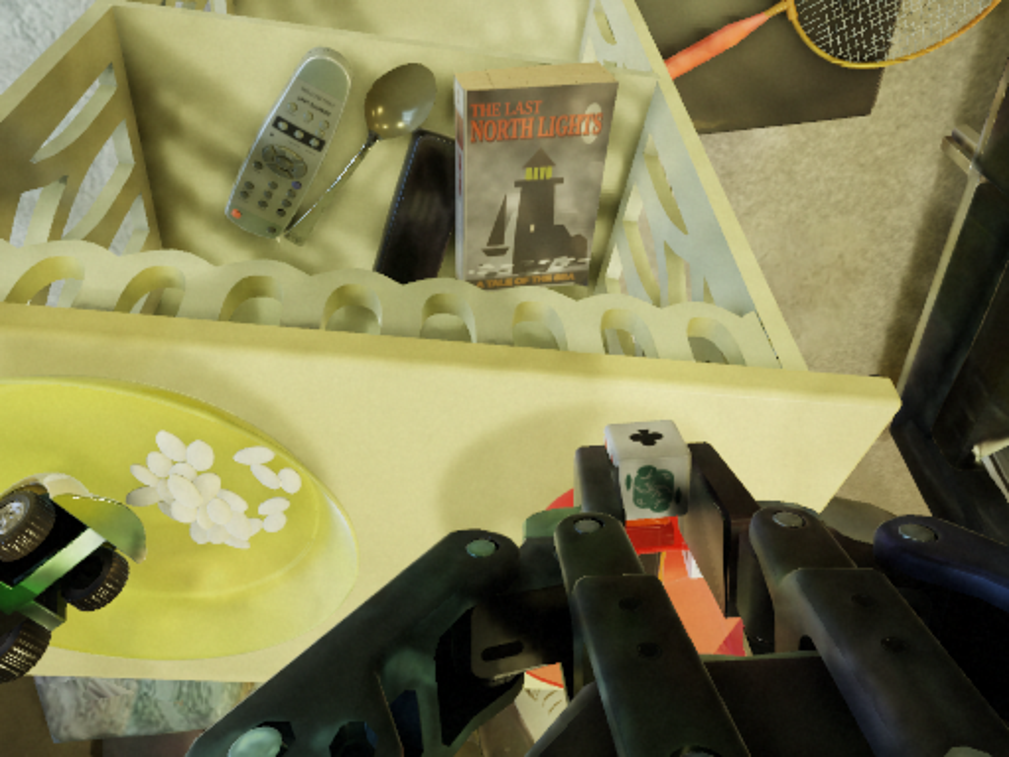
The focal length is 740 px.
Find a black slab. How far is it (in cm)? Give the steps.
Location: (414, 261)
Edges: (392, 199), (454, 218)
Size in pixels = sqrt((454 - 392)^2 + (218 - 199)^2) = 65 px
True size ≈ 5.1 cm
Depth = focal length * true size / size in pixels = 740 * 5.1 / 65 = 58.1 cm
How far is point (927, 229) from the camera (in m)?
1.585
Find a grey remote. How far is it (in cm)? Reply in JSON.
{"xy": [270, 182], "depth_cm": 55.6}
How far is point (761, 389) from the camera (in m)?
0.274
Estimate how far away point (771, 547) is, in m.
0.115
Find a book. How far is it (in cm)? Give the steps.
Location: (533, 146)
Edges: (455, 177), (602, 175)
Size in pixels = sqrt((602 - 455)^2 + (177 - 175)^2) = 147 px
True size ≈ 10.9 cm
Depth = focal length * true size / size in pixels = 740 * 10.9 / 147 = 54.9 cm
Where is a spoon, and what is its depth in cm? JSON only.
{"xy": [397, 103], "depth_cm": 53.8}
